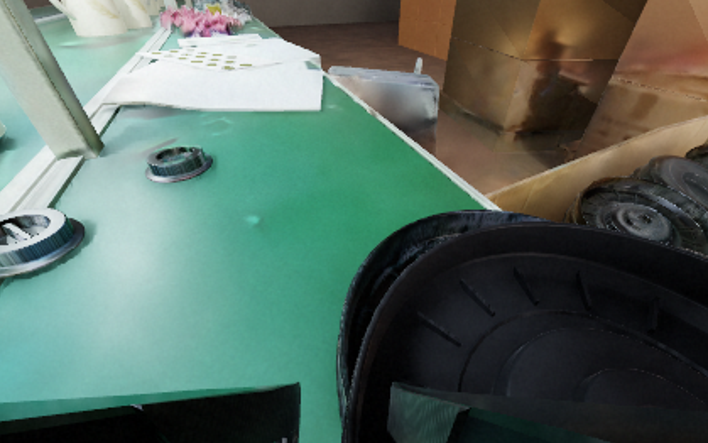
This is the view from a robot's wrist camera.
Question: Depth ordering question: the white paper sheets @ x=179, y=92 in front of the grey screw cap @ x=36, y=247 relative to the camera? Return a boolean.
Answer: false

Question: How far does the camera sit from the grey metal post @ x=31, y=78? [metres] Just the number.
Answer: 0.261

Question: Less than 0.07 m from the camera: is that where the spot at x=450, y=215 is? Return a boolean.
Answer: false

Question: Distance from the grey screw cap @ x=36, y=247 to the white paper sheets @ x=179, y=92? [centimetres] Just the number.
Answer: 36.4

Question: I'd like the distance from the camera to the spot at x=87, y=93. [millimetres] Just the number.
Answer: 509

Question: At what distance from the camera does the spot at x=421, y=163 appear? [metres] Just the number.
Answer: 0.293

